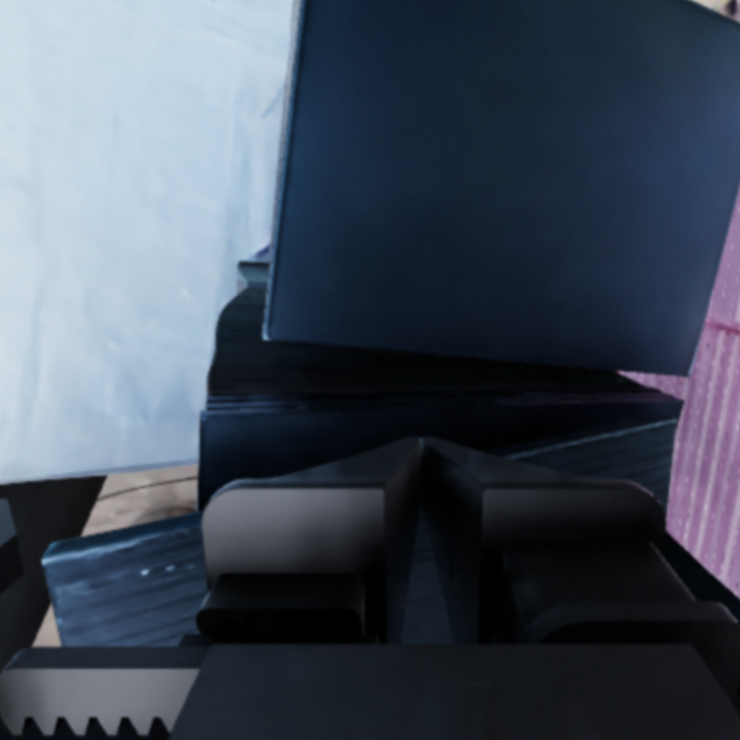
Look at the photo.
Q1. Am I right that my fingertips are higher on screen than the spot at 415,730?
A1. Yes.

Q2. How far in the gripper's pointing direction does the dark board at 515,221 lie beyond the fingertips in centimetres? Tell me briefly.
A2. 5.6 cm forward.

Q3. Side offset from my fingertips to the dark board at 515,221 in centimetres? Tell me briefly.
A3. 3.9 cm right.

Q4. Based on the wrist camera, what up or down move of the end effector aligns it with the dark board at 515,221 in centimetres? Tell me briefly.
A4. Approximately 7.0 cm up.

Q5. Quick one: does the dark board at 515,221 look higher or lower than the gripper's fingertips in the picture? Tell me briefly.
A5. In the picture, the dark board at 515,221 appears higher than the gripper's fingertips.

